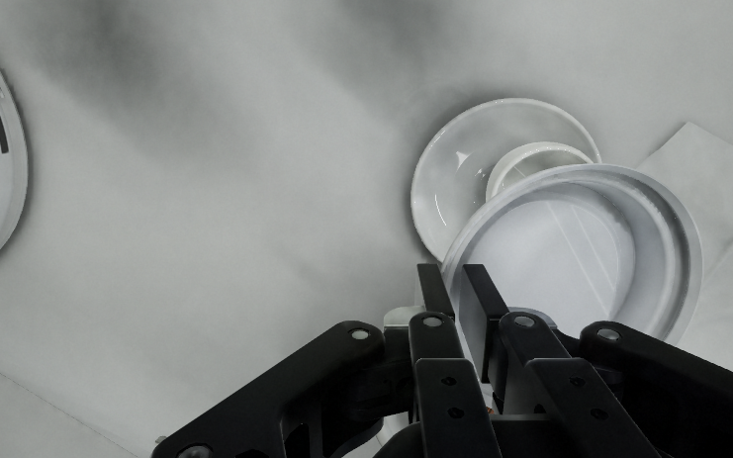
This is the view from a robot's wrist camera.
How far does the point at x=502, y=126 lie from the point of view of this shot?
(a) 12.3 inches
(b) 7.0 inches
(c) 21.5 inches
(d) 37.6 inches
(a)
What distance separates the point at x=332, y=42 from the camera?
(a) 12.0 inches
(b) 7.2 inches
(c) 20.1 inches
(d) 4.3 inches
(a)
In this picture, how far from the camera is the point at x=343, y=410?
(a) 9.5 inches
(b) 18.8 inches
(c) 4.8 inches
(c)
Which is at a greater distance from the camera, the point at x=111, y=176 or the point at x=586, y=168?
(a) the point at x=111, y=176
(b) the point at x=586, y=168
(a)
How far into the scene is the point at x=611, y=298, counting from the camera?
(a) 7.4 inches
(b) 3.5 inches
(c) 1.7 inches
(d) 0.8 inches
(a)
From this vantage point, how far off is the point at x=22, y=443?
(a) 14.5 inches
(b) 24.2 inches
(a)
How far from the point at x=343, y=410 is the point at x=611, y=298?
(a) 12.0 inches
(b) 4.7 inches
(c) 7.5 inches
(b)
